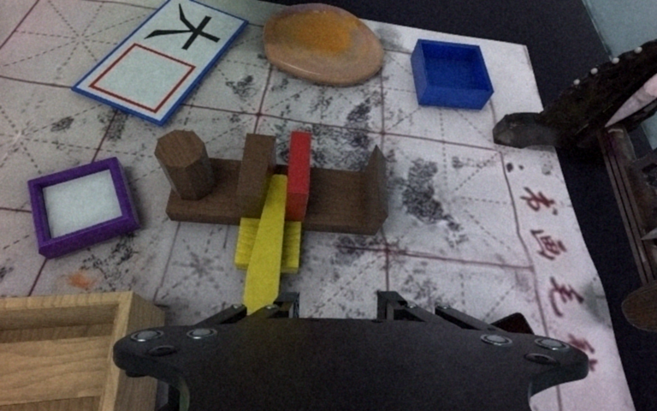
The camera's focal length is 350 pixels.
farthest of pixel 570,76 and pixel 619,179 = pixel 570,76
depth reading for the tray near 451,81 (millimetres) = 308
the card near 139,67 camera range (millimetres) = 270
